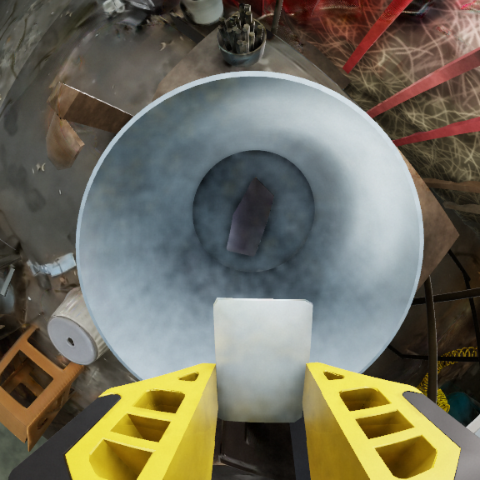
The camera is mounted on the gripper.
1. How far forward must the end effector still travel before its fingertips draw even with the flat angular block seen at x=259, y=210, in inches? Number only.
10.9
